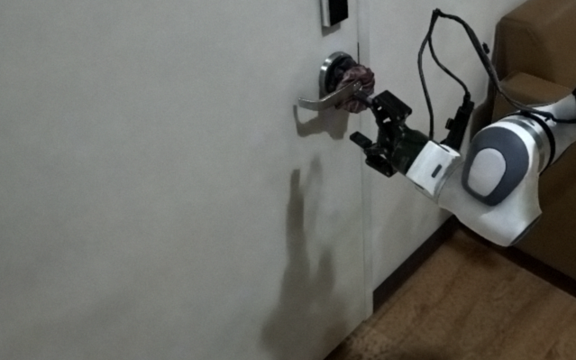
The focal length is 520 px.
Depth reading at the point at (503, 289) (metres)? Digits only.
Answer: 1.713
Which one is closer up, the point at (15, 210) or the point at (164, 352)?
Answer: point at (15, 210)
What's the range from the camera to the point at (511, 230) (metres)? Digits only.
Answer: 0.693
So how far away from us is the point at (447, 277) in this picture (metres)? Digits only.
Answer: 1.782
